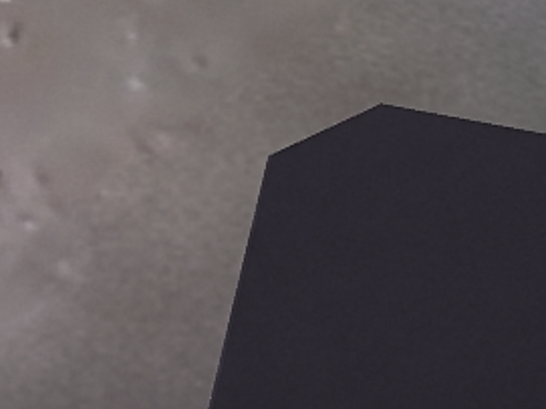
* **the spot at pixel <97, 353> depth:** 139 centimetres.
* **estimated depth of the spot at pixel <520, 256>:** 116 centimetres.
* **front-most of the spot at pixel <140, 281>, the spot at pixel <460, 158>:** The spot at pixel <460, 158>.
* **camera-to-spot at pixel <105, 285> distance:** 143 centimetres.
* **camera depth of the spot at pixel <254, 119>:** 155 centimetres.
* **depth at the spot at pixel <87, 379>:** 137 centimetres.
